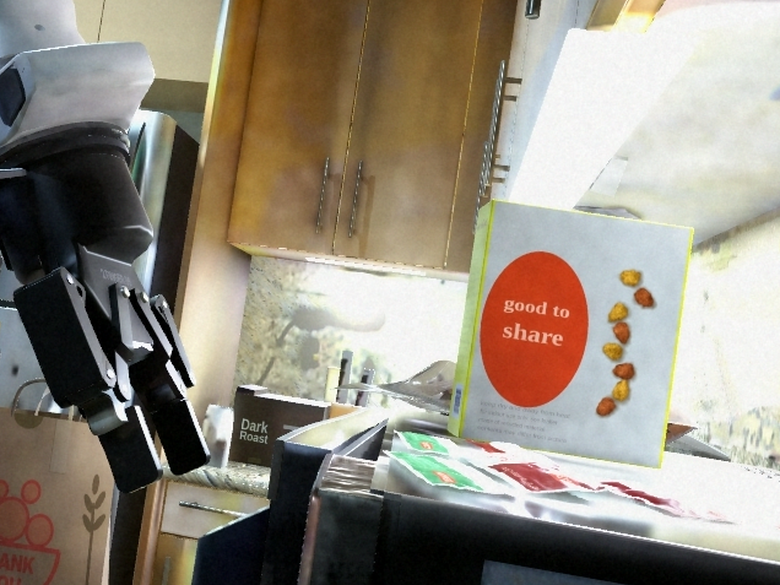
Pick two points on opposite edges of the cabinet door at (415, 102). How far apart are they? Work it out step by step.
Actual span ≈ 29.0 cm
Edge pixels: (356, 94), (465, 109)
Apparent span = sqrt((465 - 356)^2 + (109 - 94)^2) = 110 px
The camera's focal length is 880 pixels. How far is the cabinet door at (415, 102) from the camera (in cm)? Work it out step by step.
Distance = focal length * actual span / apparent span = 880 * 29.0 / 110 = 232.0 cm
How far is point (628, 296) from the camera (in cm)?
56.2
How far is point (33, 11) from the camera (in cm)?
45.2
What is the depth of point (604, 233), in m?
0.564
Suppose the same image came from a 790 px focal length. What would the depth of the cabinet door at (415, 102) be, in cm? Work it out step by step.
Distance = focal length * actual span / apparent span = 790 * 29.0 / 110 = 208.3 cm
